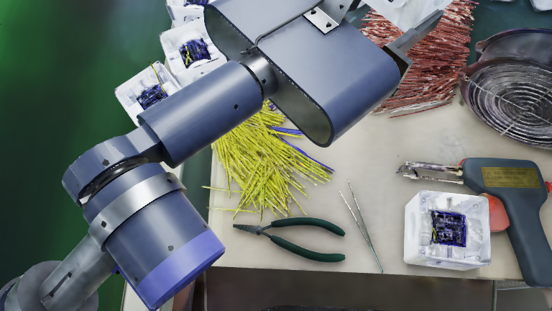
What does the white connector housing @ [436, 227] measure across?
9.7 centimeters
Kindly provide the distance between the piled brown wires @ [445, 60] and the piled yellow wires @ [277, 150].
27.6 centimeters
